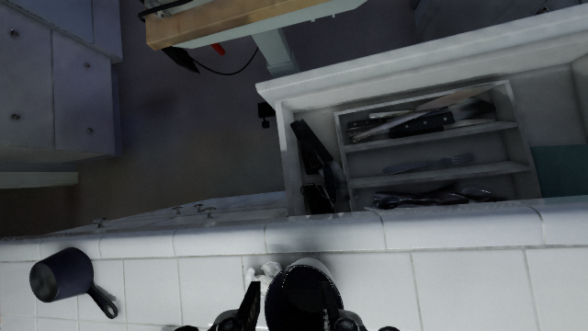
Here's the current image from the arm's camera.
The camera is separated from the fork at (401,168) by 383mm.
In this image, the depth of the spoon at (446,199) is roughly 358mm.
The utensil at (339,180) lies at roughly 391mm from the camera.
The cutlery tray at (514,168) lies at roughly 316mm from the camera.
